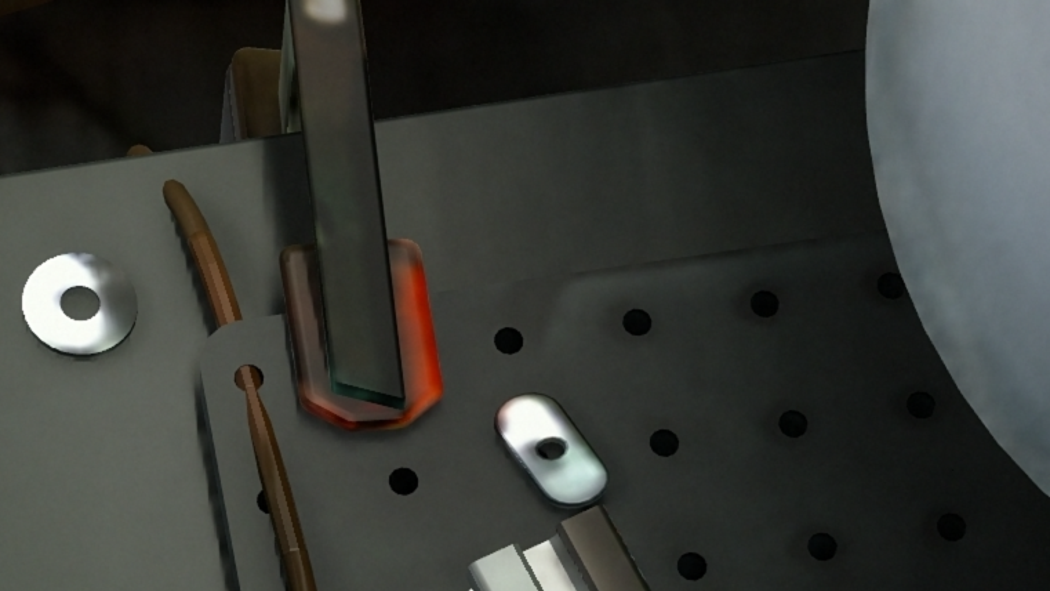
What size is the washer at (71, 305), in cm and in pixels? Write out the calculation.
Physical size ~ 2.2 cm
Edges: (22, 305), (137, 305)
Apparent size = 137 - 22 = 115 px
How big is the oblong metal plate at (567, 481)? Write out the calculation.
Physical size ~ 2.6 cm
Edges: (511, 397), (590, 503)
Apparent size = sqrt((590 - 511)**2 + (503 - 397)**2) = 132 px
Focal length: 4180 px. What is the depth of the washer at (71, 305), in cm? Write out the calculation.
Depth = focal length * physical size / apparent size = 4180 * 2.2 / 115 = 80.0 cm
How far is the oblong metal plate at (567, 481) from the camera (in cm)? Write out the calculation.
Depth = focal length * physical size / apparent size = 4180 * 2.6 / 132 = 82.3 cm
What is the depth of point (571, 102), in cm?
83.3
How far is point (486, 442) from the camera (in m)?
0.791
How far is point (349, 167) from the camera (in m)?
0.784
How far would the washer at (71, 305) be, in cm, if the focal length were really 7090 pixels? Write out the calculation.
Depth = focal length * physical size / apparent size = 7090 * 2.2 / 115 = 135.6 cm
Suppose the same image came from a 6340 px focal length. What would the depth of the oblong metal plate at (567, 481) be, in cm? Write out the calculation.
Depth = focal length * physical size / apparent size = 6340 * 2.6 / 132 = 124.9 cm
